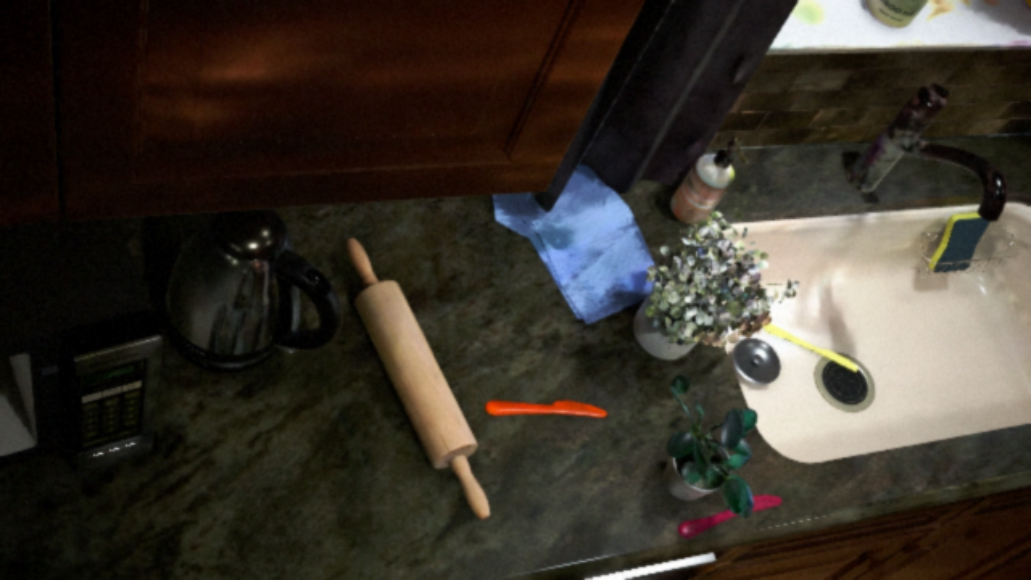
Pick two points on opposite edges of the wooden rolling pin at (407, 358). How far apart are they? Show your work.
Physical size ≈ 42.4 cm
Opposite edges: (348, 240), (487, 518)
Size in pixels = √((487 - 348)² + (518 - 240)²) = 311 px
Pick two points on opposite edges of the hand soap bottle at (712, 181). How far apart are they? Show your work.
Physical size ≈ 6.2 cm
Opposite edges: (692, 167), (726, 191)
Size in pixels = √((726 - 692)² + (191 - 167)²) = 42 px
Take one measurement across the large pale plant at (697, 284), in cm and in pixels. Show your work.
Physical size ≈ 17.4 cm
Opposite edges: (646, 298), (768, 266)
Size in pixels = √((768 - 646)² + (298 - 266)²) = 126 px
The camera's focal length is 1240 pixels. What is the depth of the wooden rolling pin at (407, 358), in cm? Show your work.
Depth = focal length × physical size / size in pixels = 1240 × 42.4 / 311 = 169.1 cm
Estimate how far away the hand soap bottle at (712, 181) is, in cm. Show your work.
Depth = focal length × physical size / size in pixels = 1240 × 6.2 / 42 = 183.0 cm
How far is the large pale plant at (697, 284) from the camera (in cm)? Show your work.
Depth = focal length × physical size / size in pixels = 1240 × 17.4 / 126 = 171.2 cm
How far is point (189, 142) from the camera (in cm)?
98.9
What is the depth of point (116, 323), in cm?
123.2
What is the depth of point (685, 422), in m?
1.729
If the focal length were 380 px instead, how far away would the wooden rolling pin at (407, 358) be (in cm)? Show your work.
Depth = focal length × physical size / size in pixels = 380 × 42.4 / 311 = 51.8 cm
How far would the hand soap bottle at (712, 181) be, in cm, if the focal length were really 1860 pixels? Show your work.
Depth = focal length × physical size / size in pixels = 1860 × 6.2 / 42 = 274.6 cm
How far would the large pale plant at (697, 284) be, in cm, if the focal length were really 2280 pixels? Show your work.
Depth = focal length × physical size / size in pixels = 2280 × 17.4 / 126 = 314.9 cm
